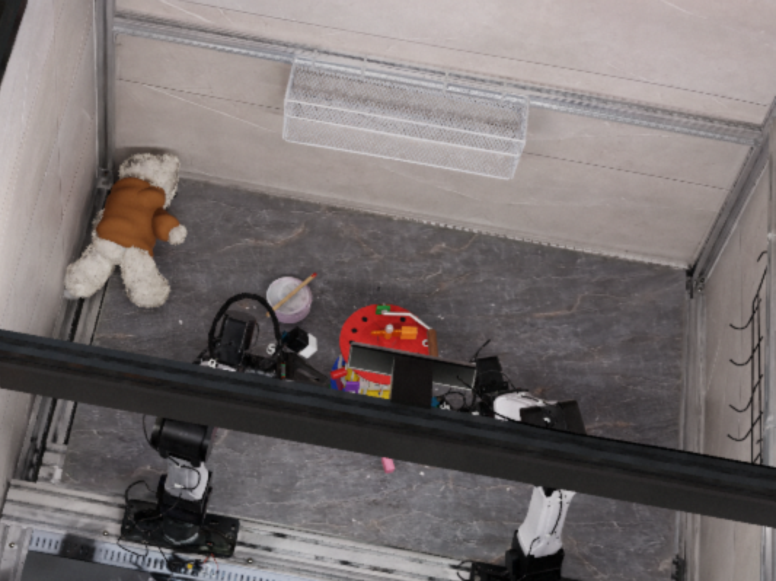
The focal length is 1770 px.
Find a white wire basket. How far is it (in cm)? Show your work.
Pixel: (290, 89)
Edges: (285, 98), (526, 139)
Span in pixels = √((526 − 285)² + (139 − 98)²) = 244 px
True span ≈ 45.1 cm
Depth = focal length × true span / span in pixels = 1770 × 45.1 / 244 = 327.2 cm
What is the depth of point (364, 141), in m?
3.394
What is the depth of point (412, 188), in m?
3.485
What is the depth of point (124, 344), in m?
3.298
